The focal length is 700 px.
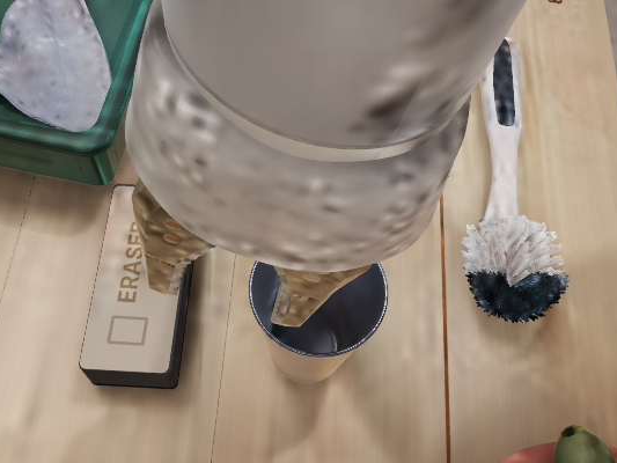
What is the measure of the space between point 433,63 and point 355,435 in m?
0.347

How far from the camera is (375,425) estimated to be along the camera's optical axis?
44.7 centimetres

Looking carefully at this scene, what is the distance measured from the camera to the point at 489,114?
0.543 meters

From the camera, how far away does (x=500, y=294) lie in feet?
1.568

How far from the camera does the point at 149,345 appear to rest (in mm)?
421

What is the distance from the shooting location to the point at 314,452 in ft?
1.434

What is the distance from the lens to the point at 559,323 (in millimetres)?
487

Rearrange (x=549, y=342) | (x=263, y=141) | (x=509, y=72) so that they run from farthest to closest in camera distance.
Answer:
(x=509, y=72)
(x=549, y=342)
(x=263, y=141)

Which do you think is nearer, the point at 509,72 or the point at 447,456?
the point at 447,456

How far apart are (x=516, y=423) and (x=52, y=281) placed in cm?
32.1

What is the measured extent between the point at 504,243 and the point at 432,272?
0.056 metres

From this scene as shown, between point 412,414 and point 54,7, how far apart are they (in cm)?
41.9

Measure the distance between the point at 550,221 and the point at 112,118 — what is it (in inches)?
12.63

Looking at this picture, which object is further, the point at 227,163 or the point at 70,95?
the point at 70,95

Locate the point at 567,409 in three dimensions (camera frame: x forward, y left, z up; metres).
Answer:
(0.460, -0.171, -0.117)

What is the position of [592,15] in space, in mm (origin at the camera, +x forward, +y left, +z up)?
(622, -254, 193)

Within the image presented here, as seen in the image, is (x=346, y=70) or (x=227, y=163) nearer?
(x=346, y=70)

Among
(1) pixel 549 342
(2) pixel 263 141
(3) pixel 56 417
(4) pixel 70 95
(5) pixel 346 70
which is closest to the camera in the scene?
(5) pixel 346 70

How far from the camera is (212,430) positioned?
1.441ft

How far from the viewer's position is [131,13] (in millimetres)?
579

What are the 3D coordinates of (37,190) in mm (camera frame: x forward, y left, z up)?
(505, 192, 29)

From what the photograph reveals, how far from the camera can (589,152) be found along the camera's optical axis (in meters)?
0.555

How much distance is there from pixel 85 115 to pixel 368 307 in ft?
0.867
